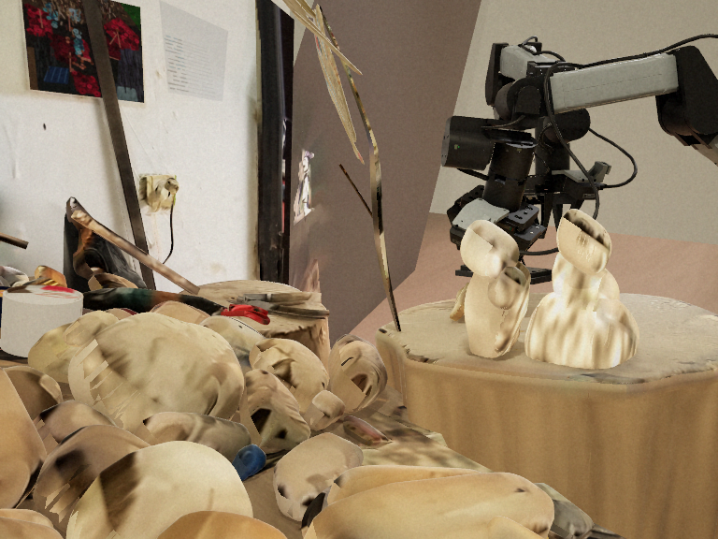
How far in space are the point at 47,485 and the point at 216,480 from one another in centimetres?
15.0

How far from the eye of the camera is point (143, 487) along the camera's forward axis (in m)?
0.591

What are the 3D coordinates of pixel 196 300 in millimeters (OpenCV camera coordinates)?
(-269, 52, 1276)

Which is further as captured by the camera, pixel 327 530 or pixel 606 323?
pixel 606 323

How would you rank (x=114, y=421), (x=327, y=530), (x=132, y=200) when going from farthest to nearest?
(x=132, y=200) > (x=114, y=421) > (x=327, y=530)

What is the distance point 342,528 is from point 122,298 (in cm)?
77.9

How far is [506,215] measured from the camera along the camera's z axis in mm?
1096

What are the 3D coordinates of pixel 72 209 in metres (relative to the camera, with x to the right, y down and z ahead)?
(-0.522, -0.110, 1.400)

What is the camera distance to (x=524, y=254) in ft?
3.451

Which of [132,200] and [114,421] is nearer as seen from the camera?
[114,421]

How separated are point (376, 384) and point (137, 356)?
0.317 metres

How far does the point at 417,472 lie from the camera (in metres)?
0.689

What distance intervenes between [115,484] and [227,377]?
0.293 metres

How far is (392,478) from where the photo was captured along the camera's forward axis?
0.660m

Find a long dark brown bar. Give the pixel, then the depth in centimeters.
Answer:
[127, 188], 159.9 centimeters

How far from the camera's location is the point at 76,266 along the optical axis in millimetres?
1356

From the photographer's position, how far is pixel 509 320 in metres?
0.925

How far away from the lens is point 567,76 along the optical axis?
3.457 feet
